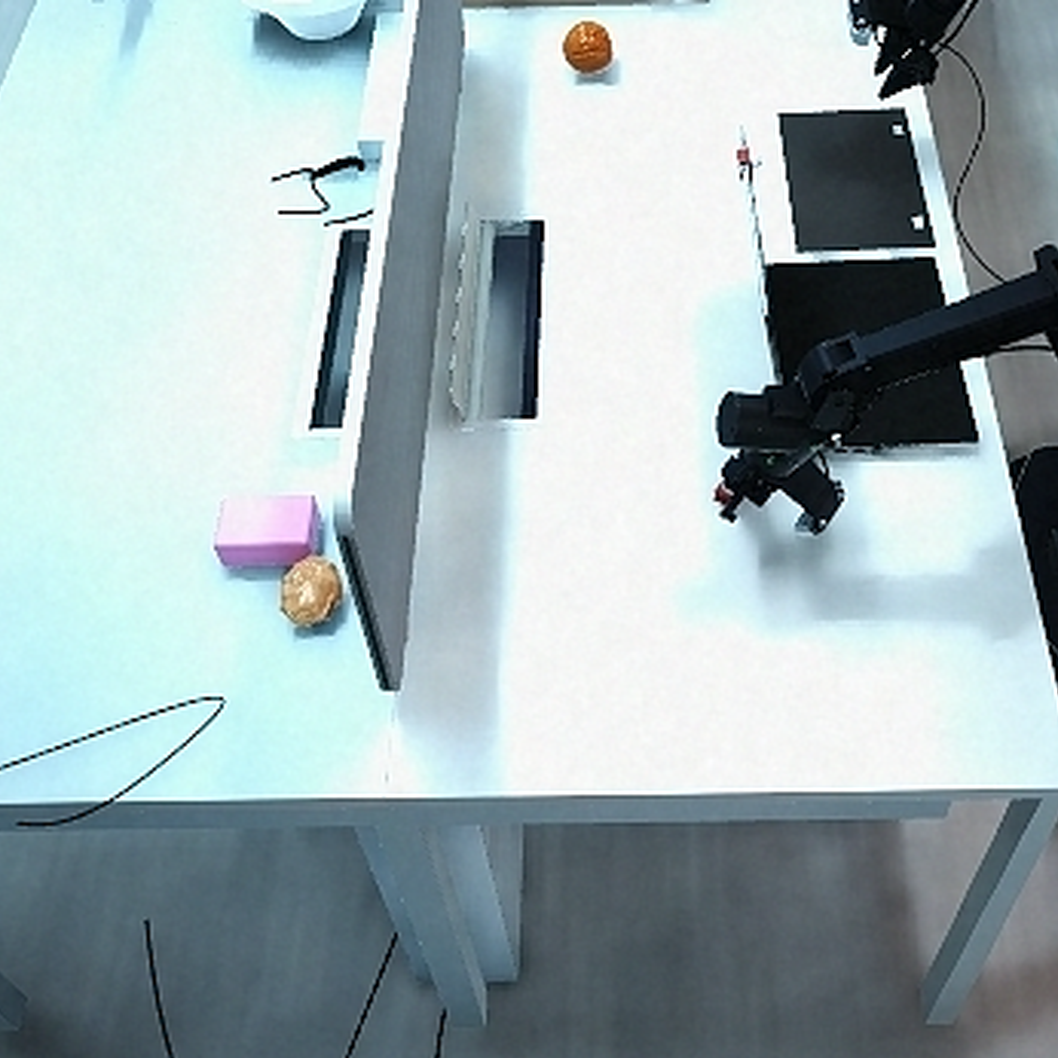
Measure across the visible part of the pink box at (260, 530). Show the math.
True span: about 11.5 cm
Opposite edges: (217, 530), (318, 530)
Span in the image = 318 - 217 = 101 px
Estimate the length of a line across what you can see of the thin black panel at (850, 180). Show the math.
True span: about 18.8 cm
Opposite edges: (786, 186), (920, 175)
Span in the image = sqrt((920 - 786)^2 + (186 - 175)^2) = 134 px
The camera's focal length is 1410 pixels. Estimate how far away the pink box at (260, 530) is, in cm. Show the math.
Distance = focal length * true span / span in the image = 1410 * 11.5 / 101 = 160.5 cm
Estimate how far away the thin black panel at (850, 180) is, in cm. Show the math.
Distance = focal length * true span / span in the image = 1410 * 18.8 / 134 = 197.8 cm
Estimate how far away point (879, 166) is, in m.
1.984
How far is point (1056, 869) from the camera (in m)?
2.137
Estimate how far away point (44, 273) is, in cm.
194.8
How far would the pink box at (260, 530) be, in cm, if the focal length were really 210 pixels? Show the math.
Distance = focal length * true span / span in the image = 210 * 11.5 / 101 = 23.9 cm
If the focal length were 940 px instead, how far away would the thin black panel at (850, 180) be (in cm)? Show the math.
Distance = focal length * true span / span in the image = 940 * 18.8 / 134 = 131.9 cm
